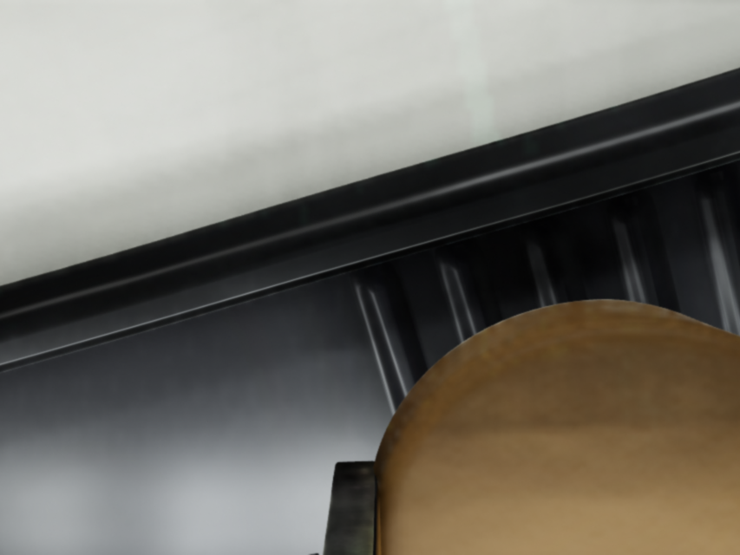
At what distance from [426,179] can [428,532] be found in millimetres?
58

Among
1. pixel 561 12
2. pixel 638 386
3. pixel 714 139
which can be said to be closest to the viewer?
pixel 638 386

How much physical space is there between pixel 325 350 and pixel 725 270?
8.1cm

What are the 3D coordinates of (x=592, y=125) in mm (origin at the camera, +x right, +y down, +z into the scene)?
(37, -25, 168)

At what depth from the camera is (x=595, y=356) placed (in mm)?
142

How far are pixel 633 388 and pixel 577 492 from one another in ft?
0.057

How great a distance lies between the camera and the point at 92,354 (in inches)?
8.06

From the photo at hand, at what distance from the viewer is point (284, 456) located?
20.9cm

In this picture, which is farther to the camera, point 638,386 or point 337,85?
point 337,85

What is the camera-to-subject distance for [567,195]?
0.168 meters

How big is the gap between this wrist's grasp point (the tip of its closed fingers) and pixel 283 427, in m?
0.068

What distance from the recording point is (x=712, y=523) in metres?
0.147

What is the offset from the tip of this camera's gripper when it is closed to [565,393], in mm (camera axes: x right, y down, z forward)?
(-8, -19, -24)

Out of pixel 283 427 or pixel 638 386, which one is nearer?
pixel 638 386

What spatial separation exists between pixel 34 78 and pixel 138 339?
2.16 inches

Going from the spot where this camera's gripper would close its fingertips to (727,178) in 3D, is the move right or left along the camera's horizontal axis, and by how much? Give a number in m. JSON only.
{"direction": "right", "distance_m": 0.033}

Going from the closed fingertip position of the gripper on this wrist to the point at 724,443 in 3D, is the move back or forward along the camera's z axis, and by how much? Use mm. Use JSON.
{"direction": "back", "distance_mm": 22}

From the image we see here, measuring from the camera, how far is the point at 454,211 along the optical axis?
6.62 inches

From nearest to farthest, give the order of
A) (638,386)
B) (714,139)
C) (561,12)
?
1. (638,386)
2. (714,139)
3. (561,12)

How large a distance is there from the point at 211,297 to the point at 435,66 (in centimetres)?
6.3

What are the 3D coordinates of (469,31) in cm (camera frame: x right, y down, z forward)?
(1.9, -4.7, 19.3)

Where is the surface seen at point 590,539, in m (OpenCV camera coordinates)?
(0.032, 0.039, 0.148)

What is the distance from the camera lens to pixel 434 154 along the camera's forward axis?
198 millimetres

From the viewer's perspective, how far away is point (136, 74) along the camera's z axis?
195 millimetres

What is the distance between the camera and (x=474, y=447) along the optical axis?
5.70 inches

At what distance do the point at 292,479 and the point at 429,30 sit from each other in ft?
0.312
